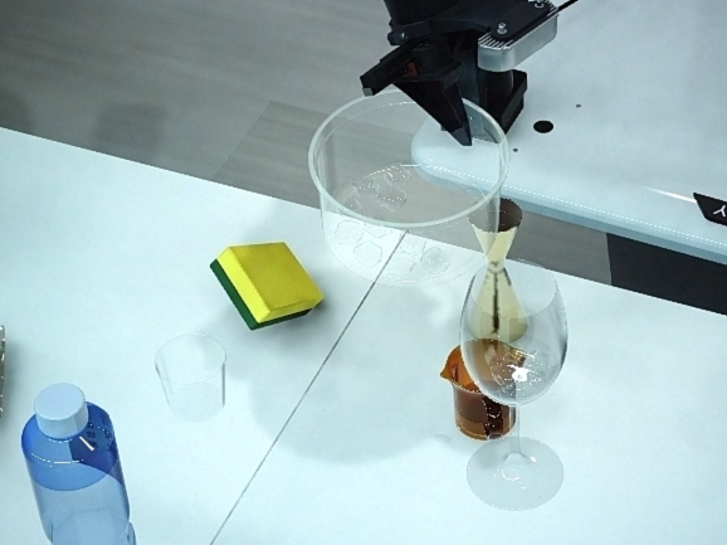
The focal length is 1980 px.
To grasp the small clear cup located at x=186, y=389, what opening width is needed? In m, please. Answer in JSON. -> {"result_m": 0.05}
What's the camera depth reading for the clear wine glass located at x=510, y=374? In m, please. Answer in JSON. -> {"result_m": 1.43}
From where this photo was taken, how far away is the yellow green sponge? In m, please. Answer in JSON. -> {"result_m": 1.63}
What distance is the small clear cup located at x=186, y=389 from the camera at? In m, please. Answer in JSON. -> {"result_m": 1.59}
